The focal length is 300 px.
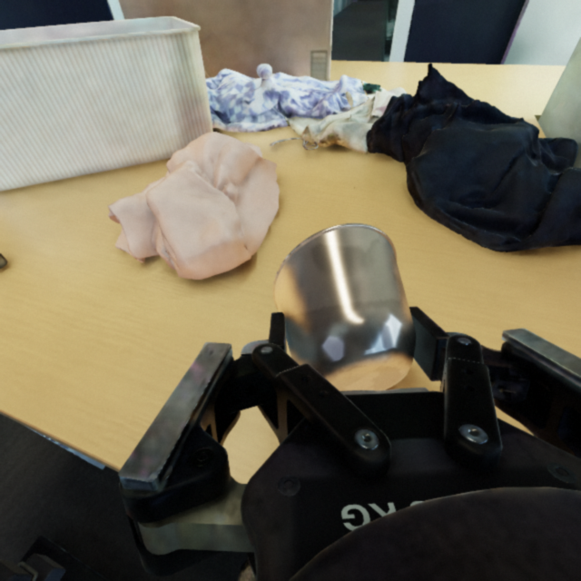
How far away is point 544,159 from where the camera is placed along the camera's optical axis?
15.66 inches

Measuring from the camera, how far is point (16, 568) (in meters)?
0.198

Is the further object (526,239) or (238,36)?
(238,36)

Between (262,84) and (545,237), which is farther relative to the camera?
(262,84)

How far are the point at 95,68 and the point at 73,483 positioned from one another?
3.242 feet

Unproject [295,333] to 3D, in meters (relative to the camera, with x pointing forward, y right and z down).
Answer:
(0.146, 0.002, 0.021)

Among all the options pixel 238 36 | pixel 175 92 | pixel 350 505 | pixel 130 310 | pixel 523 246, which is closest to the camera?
pixel 350 505

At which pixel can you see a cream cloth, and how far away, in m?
[348,124], 0.494 m

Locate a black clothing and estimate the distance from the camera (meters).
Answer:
(465, 138), 0.363 meters

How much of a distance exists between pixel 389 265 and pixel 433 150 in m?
0.298

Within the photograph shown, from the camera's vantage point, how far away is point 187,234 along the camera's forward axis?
10.92 inches

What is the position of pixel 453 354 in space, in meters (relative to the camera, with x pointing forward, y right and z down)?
(0.113, 0.060, 0.024)

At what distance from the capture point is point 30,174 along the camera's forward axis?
17.78 inches

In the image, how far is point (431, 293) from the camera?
0.280 meters

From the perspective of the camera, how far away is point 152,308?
0.280 metres

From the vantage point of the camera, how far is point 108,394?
223 millimetres

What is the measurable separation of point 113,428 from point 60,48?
45.8 centimetres

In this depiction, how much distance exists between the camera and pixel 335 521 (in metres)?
0.061

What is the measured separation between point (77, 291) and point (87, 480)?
825 mm
